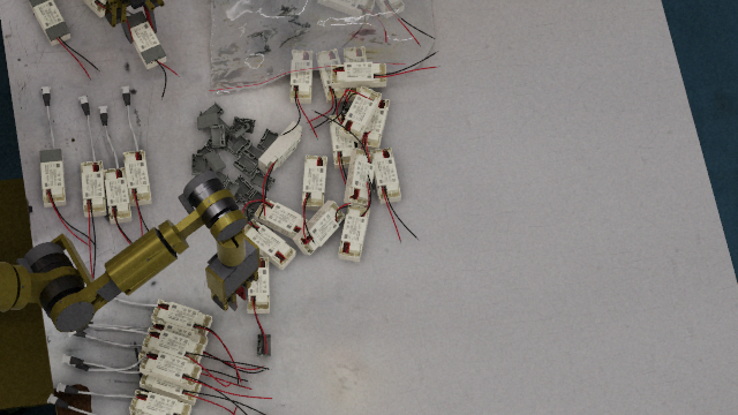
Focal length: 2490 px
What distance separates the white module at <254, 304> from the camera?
4.47 m.
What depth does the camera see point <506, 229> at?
4.57 m.
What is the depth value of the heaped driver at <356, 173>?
4.56 m.
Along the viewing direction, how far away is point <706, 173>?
4.63 m.
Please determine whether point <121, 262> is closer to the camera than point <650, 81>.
Yes.
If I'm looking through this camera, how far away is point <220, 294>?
4.28 m.
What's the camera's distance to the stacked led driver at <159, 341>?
4.40 m.
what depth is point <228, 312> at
4.49 m.
